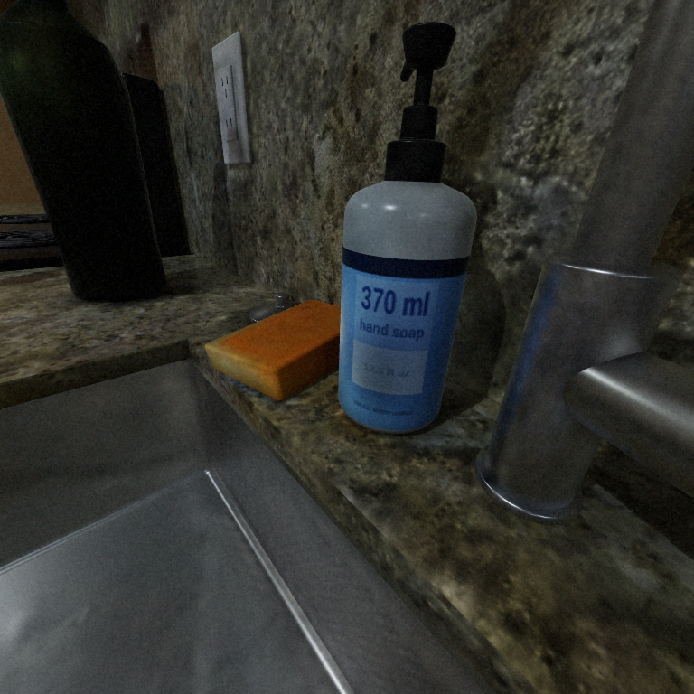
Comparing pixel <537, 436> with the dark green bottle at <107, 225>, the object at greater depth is the dark green bottle at <107, 225>.
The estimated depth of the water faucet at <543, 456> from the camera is 13.0 cm.
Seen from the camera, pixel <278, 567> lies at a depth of 25.3 cm.
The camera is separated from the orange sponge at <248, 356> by 21.6 cm.
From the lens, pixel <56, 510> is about 27.0 cm away.
